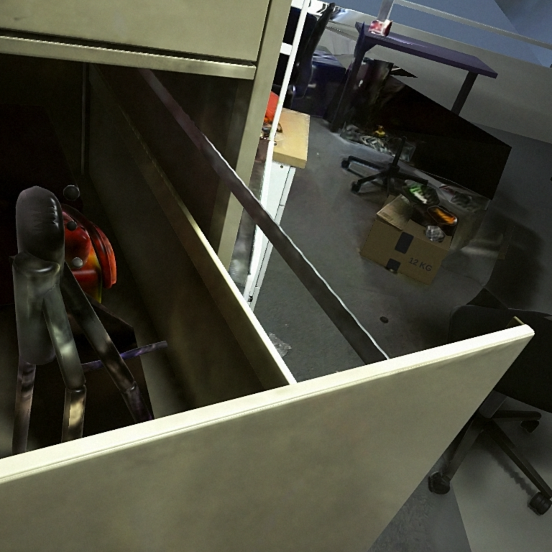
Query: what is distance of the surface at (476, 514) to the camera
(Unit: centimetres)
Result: 165.4
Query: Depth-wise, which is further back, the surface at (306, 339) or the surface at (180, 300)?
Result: surface at (306, 339)
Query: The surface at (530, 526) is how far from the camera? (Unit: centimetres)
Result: 166.9
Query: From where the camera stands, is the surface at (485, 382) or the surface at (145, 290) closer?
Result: surface at (485, 382)
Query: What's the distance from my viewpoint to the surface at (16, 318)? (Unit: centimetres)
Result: 24.1
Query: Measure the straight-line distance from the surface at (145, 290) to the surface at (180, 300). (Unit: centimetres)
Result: 11.5
